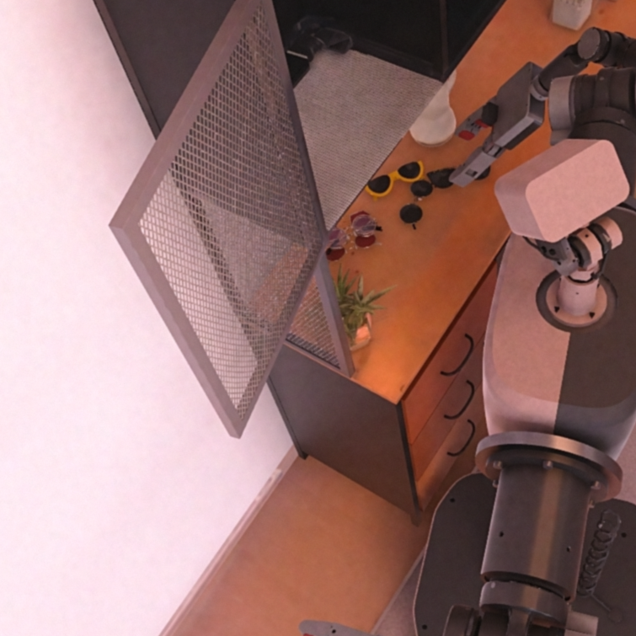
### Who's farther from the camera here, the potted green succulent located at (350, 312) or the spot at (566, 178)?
Probably the potted green succulent located at (350, 312).

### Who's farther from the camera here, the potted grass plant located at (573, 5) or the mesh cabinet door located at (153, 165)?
Probably the potted grass plant.

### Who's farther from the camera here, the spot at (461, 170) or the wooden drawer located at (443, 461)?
Probably the wooden drawer located at (443, 461).

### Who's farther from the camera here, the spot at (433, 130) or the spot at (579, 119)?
Probably the spot at (433, 130).

